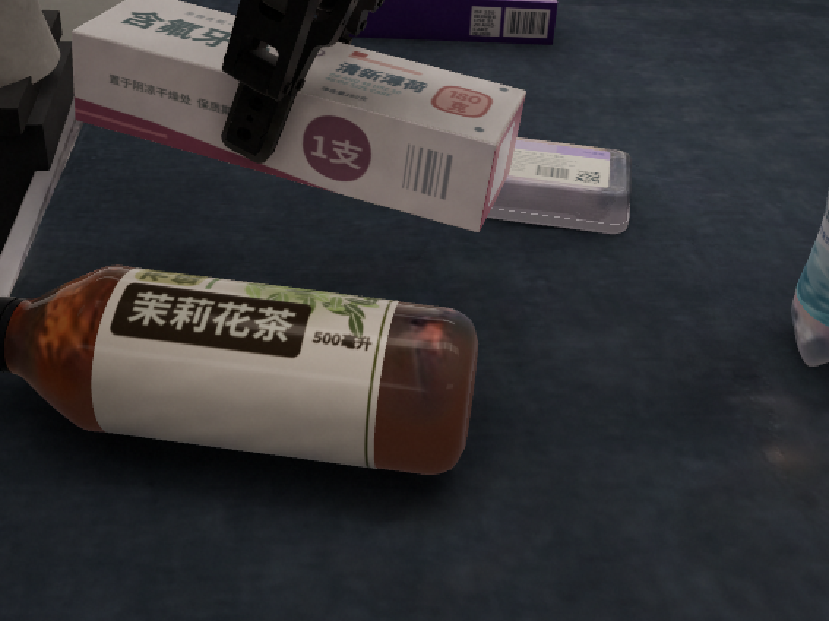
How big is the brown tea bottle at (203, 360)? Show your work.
Real span ≈ 18.3 cm
Opposite edges: (6, 334), (471, 396)
Span in pixels = √((471 - 6)² + (396 - 334)²) = 469 px
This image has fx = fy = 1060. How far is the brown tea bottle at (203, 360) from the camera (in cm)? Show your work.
Depth = focal length · real span / span in pixels = 1060 · 18.3 / 469 = 41.4 cm
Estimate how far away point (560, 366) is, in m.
0.491
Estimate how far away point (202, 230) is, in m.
0.569
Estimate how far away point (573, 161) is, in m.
0.614
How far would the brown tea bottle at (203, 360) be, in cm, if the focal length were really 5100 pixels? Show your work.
Depth = focal length · real span / span in pixels = 5100 · 18.3 / 469 = 199.0 cm
